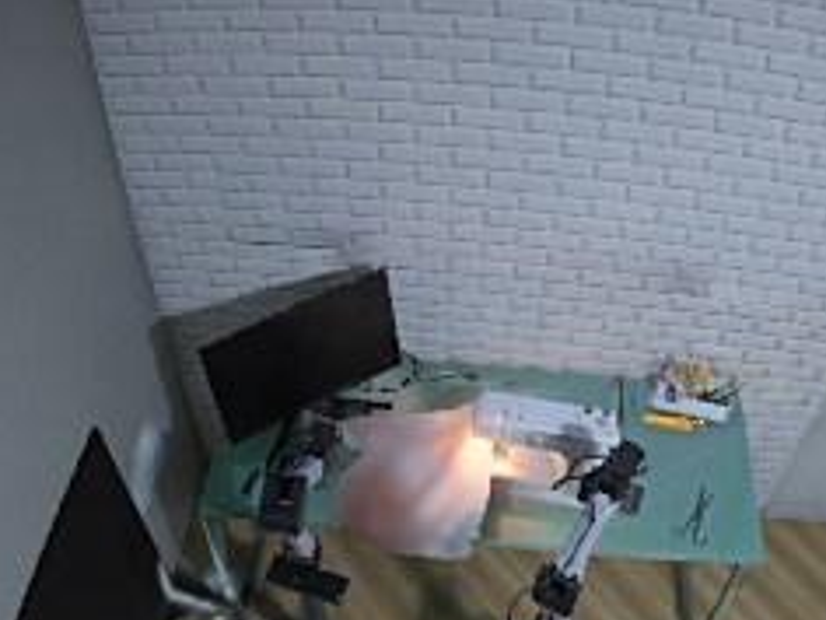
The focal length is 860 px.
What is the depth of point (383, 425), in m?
2.407
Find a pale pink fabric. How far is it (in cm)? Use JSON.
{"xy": [393, 506], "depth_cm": 223.8}
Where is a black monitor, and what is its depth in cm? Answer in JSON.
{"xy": [341, 348], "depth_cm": 230.7}
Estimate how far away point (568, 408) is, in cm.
213.5
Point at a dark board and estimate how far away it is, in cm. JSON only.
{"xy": [96, 576], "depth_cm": 226.0}
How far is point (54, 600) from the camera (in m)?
2.009
